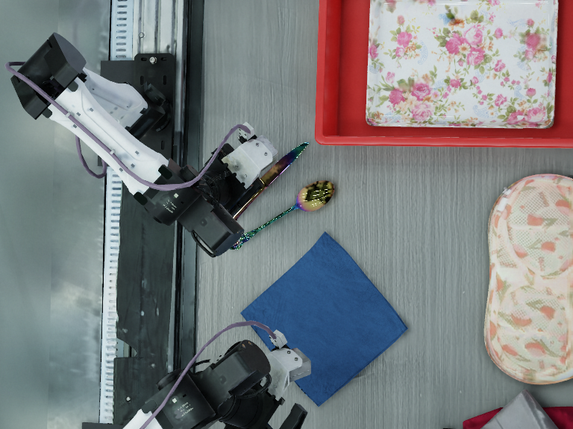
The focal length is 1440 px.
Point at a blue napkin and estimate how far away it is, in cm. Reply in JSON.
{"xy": [334, 325], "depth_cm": 231.6}
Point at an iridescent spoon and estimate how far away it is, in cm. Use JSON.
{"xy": [315, 195], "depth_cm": 233.3}
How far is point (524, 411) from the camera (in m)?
2.181
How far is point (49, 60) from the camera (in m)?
2.005
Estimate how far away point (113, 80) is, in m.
2.429
